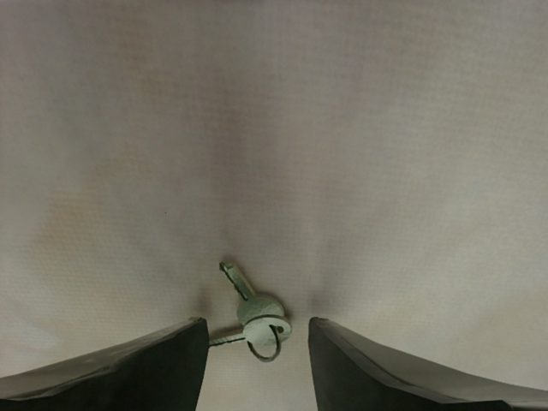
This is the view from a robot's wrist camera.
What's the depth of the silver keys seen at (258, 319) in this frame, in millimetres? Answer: Approximately 104mm.
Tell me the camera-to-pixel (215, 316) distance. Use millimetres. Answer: It's 108mm away.
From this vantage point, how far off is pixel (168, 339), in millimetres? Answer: Somewhere near 67mm.
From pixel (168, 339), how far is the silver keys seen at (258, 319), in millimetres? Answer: Somewhere around 42mm.
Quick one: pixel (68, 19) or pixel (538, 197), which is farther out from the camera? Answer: Pixel (538, 197), by depth.
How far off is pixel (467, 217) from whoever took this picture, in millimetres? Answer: I'd estimate 88mm.
